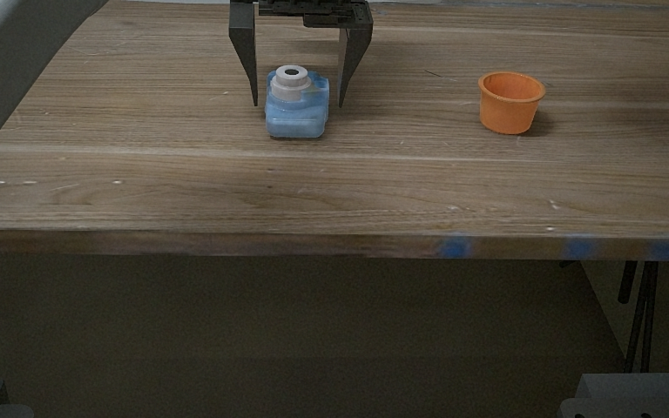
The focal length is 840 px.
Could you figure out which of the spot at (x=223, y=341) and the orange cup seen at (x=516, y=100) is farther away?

the spot at (x=223, y=341)

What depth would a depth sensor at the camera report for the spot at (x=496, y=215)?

2.2 feet

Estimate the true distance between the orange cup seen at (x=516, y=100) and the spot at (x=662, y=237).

0.6 feet

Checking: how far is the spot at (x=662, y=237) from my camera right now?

2.2 feet

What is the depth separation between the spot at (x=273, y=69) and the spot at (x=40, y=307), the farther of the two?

3.1 feet

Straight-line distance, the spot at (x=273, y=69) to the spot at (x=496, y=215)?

1.0 feet

